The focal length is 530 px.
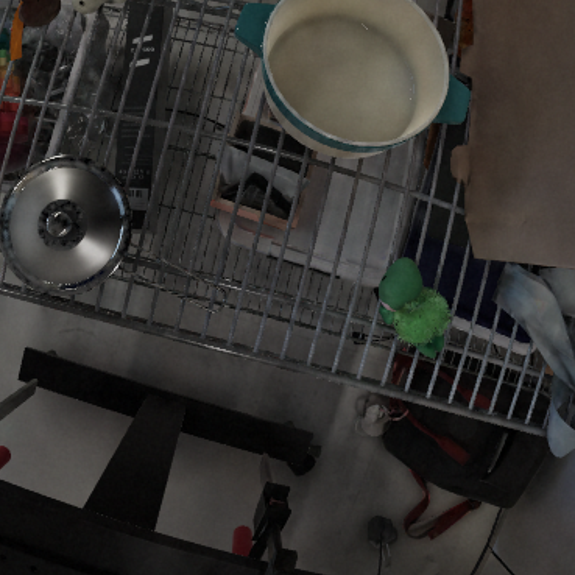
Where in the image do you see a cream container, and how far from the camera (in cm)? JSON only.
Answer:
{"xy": [351, 67], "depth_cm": 37.8}

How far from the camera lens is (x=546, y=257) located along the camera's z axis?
32.3cm

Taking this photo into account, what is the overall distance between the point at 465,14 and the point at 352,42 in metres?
0.510

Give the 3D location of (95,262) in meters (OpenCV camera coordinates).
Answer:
(-0.127, -0.018, 0.336)

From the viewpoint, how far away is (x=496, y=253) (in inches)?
14.49

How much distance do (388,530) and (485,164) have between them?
0.781 m

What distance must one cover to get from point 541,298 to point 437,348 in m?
0.096

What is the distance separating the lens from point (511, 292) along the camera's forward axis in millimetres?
398

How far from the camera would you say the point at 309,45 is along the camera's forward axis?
37.4cm

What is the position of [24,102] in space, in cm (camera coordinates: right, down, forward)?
(-19.6, -14.9, 35.4)

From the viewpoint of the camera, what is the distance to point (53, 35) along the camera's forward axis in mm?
787

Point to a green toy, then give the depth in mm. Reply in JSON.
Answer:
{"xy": [429, 323], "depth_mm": 368}

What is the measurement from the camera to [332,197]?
2.646 ft

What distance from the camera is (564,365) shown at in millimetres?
394

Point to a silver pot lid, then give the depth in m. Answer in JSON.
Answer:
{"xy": [63, 209], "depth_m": 0.329}

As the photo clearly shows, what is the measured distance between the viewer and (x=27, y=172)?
325 millimetres

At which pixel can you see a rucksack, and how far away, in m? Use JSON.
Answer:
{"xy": [500, 460], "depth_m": 1.001}
